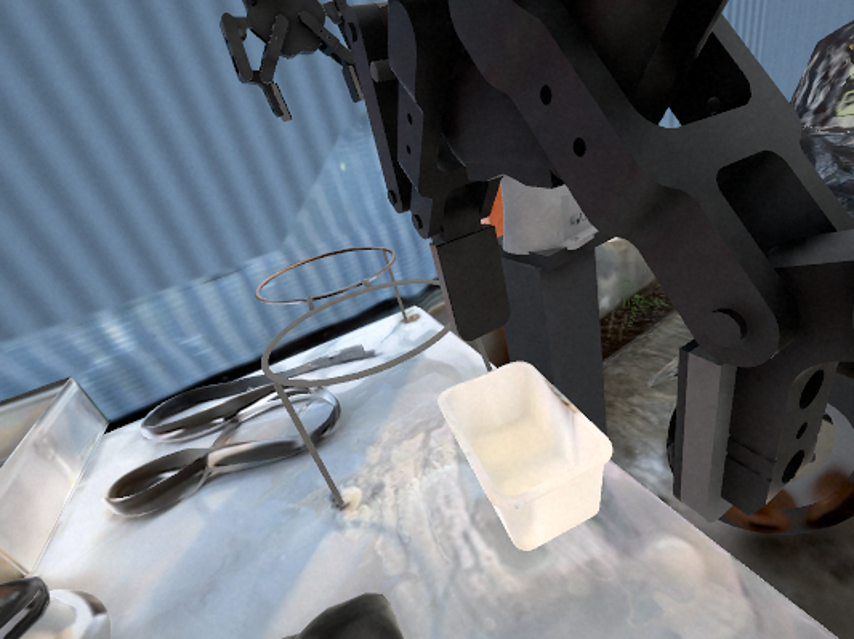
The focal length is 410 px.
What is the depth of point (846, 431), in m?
0.926
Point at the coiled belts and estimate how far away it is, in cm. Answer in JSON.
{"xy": [143, 476], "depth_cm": 40.1}
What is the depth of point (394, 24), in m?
0.080
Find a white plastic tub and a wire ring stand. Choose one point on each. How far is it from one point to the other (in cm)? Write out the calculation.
White plastic tub: pixel (537, 471), depth ≈ 32.1 cm
Wire ring stand: pixel (406, 356), depth ≈ 27.8 cm
Gap in the image plane ≈ 13.3 cm
Depth gap = 32.1 − 27.8 = 4.3 cm
Straight-line distance = √(gap in the image plane² + depth gap²) = √(13.3² + 4.3²) = 14.0 cm
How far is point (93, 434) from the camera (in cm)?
48.3
